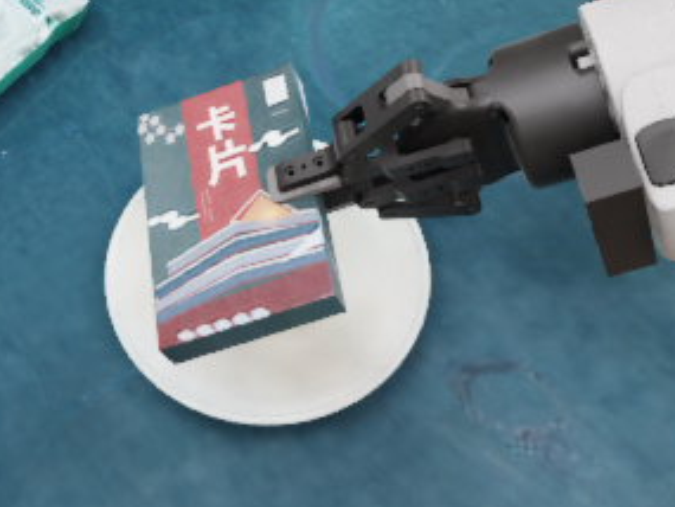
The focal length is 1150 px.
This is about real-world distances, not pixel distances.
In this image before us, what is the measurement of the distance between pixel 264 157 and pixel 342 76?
0.677ft

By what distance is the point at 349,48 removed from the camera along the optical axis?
0.810 meters

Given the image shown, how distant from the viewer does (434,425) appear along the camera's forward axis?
2.240 feet

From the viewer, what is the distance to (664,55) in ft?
1.717

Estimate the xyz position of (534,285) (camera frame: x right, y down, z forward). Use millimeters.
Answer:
(124, 20, 731)

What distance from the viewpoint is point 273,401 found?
2.167 ft

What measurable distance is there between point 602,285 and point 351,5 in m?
0.272

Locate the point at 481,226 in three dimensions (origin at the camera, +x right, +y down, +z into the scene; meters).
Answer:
(0.094, -0.018, 0.749)

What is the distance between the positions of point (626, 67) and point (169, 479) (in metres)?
0.339

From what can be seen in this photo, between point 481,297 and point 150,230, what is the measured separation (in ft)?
0.736

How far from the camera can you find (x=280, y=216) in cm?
59.2

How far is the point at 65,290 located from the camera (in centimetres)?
70.7

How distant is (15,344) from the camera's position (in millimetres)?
688

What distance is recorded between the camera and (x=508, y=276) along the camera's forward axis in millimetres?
733

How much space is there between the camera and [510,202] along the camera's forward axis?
758 millimetres

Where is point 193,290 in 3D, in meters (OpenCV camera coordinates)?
(-0.075, 0.019, 0.591)
